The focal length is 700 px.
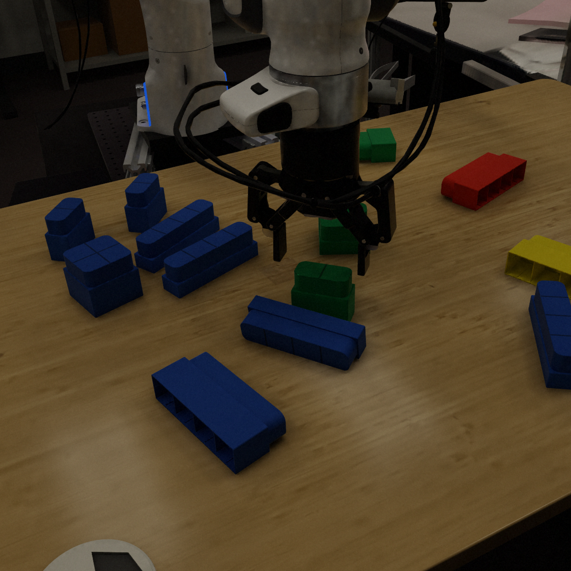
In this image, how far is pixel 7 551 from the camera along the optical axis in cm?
53.5

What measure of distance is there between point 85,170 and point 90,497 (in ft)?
2.634

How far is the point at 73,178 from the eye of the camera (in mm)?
1229

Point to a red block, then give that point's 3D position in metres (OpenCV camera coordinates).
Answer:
[490,175], at (0.282, -0.152, 0.961)

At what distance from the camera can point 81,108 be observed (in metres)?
1.571

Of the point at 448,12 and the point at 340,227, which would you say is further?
the point at 448,12

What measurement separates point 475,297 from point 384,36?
0.812m

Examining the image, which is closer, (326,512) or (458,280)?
(326,512)

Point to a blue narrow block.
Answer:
(283, 335)

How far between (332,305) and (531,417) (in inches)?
8.84

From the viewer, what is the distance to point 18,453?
2.025 feet

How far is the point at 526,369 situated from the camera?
68.2 cm

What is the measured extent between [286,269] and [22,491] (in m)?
0.393

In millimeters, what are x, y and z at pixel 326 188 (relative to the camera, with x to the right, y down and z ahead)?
(40, -94, 672)

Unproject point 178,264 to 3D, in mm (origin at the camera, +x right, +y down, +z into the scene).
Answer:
(-121, -23, 788)

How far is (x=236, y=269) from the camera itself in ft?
2.783

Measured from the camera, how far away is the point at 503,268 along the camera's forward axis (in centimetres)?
82.9

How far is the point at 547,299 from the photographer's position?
2.321ft

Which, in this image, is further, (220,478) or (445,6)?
(445,6)

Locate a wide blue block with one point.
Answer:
[202,390]
